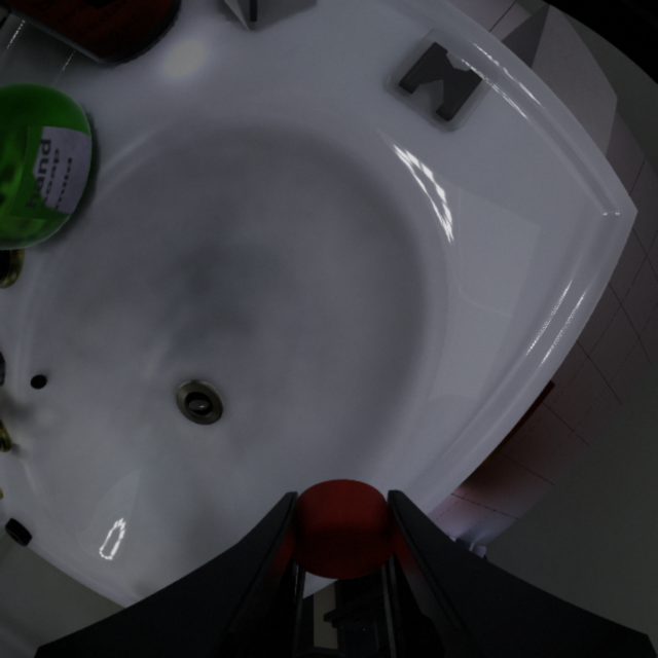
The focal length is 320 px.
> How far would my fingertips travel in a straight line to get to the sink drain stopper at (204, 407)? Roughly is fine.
31 centimeters
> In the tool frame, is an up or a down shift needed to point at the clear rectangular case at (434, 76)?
up
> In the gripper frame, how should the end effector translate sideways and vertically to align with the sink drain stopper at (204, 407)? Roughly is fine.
left: 16 centimeters / down: 10 centimeters
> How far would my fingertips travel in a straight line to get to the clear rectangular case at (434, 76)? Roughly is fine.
20 centimeters
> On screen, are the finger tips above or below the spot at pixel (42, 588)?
above
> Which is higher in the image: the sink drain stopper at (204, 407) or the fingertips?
the sink drain stopper at (204, 407)
